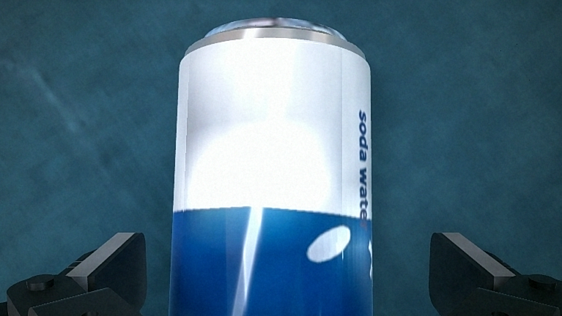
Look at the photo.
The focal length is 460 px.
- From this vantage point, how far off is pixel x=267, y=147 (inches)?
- The z-distance from the camera to pixel x=267, y=147 is 4.8 inches.
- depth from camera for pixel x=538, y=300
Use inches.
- Seen from the camera, pixel x=538, y=300 lies at a depth of 3.4 inches.
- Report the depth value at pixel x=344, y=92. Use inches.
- The distance between the lens and pixel x=344, y=92 is 5.2 inches.
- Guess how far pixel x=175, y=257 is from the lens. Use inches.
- In this image, the depth of pixel x=175, y=257 is roughly 5.3 inches.
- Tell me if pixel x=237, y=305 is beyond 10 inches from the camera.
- no
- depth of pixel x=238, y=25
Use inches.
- In this image, the depth of pixel x=238, y=25 is roughly 5.3 inches.
